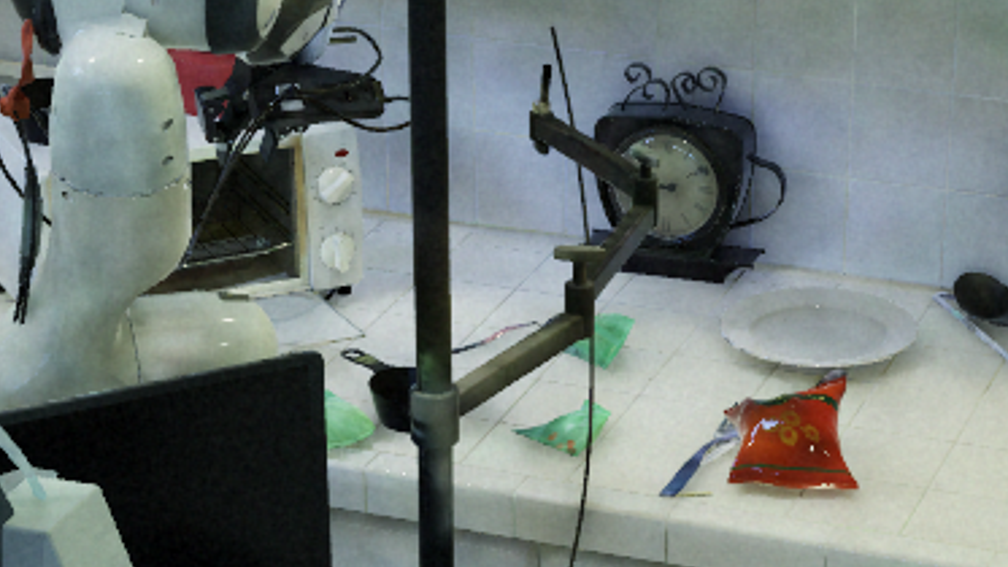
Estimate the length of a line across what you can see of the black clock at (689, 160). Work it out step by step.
Actual size ~ 22.9 cm
Edge pixels: (681, 280), (695, 78)
Apparent size = sqrt((695 - 681)**2 + (280 - 78)**2) = 202 px
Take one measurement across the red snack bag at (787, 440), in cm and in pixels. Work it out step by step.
Actual size ~ 9.3 cm
Edge pixels: (782, 394), (793, 488)
Apparent size = sqrt((793 - 782)**2 + (488 - 394)**2) = 95 px
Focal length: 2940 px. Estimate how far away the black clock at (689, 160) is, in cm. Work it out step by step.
Distance = focal length * actual size / apparent size = 2940 * 22.9 / 202 = 333.3 cm
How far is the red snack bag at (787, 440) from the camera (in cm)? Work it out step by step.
Distance = focal length * actual size / apparent size = 2940 * 9.3 / 95 = 287.8 cm
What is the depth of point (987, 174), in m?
3.192
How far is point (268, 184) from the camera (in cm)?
324.5
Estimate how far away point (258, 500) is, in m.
2.232
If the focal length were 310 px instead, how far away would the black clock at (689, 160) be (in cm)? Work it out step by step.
Distance = focal length * actual size / apparent size = 310 * 22.9 / 202 = 35.1 cm
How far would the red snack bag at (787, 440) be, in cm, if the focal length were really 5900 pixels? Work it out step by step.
Distance = focal length * actual size / apparent size = 5900 * 9.3 / 95 = 577.6 cm
